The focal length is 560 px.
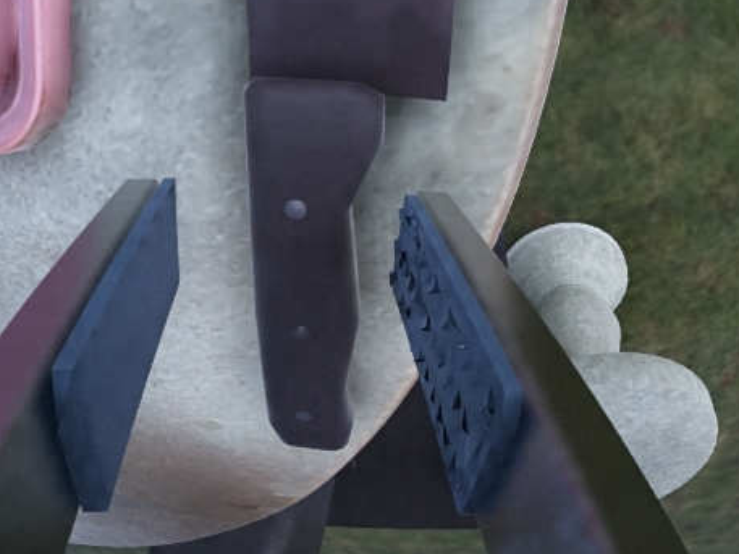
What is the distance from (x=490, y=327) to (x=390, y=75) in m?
0.05

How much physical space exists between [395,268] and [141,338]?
47 mm

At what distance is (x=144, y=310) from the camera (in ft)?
0.23

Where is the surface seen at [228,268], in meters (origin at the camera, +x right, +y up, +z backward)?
(-0.033, 0.002, -0.130)

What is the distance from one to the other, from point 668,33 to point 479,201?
623 mm

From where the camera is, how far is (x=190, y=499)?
0.23 m

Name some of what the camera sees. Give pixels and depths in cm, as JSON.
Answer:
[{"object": "kitchen knife", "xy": [356, 42], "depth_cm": 8.4}]

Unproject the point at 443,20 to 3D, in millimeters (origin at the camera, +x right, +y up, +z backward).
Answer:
(12, 40, -81)

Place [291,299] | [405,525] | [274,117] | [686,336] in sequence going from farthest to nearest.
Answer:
[686,336], [405,525], [291,299], [274,117]

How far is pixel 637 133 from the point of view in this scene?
0.65 m

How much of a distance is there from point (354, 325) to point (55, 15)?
0.09 meters

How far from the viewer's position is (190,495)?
0.725 feet

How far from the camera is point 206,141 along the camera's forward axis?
10.7 centimetres

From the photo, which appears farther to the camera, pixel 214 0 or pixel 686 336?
pixel 686 336

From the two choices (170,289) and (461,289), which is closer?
(461,289)

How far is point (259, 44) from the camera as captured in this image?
8.5cm

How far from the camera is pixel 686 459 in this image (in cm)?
55.7

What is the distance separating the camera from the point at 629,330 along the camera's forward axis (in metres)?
0.87
